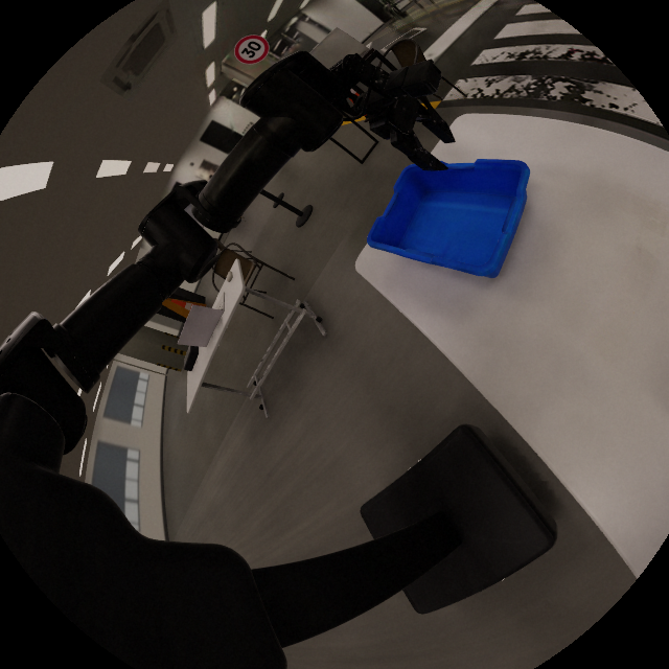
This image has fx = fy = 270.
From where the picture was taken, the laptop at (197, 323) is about 165.6 cm away.
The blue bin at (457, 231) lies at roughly 47.7 cm from the camera.
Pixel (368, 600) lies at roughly 32.6 cm from the camera.
